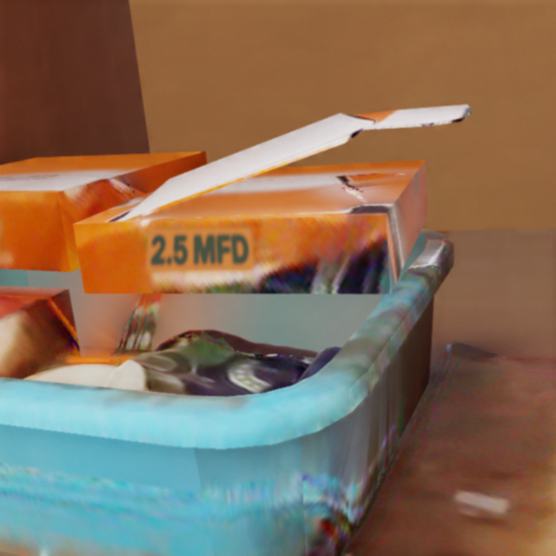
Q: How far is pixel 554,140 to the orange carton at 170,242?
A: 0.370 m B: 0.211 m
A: A
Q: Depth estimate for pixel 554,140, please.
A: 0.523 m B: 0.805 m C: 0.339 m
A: A
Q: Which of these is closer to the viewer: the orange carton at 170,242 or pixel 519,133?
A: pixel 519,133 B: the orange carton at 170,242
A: B
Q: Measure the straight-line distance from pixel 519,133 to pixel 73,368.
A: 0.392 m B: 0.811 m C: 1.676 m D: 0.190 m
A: A
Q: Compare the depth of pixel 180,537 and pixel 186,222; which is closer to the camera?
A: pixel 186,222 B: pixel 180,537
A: B
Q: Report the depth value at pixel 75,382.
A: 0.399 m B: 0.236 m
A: B
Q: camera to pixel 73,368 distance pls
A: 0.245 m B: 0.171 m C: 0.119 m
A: A
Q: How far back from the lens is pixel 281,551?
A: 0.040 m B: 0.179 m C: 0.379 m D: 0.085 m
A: B
